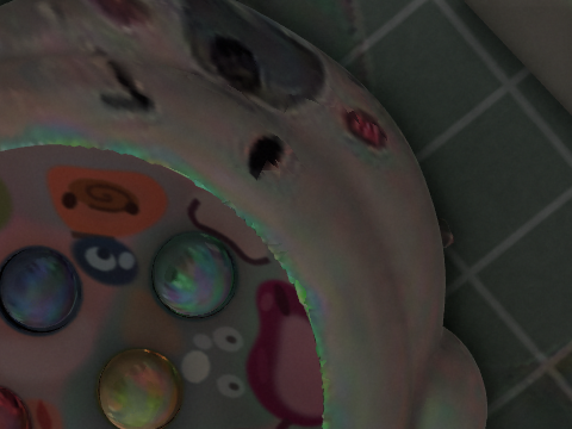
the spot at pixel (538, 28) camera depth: 24.0 cm
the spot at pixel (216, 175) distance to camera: 23.4 cm
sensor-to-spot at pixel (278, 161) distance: 23.8 cm
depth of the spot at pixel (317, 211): 23.9 cm
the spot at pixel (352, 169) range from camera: 24.9 cm
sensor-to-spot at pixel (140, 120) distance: 23.5 cm
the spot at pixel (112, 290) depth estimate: 23.7 cm
